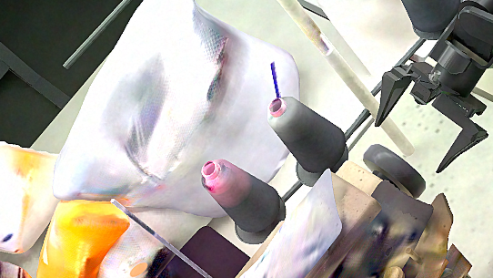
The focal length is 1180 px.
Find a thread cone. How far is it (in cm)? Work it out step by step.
Pixel: (310, 141)
Edge pixels: (287, 148), (321, 115)
Apparent size = √((321 - 287)² + (148 - 115)²) = 47 px
Actual size ≈ 7.0 cm
Distance from the camera = focal length · actual size / apparent size = 1180 · 7.0 / 47 = 175.7 cm
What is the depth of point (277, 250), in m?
1.451
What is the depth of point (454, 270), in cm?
151.9
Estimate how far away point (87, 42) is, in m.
1.474
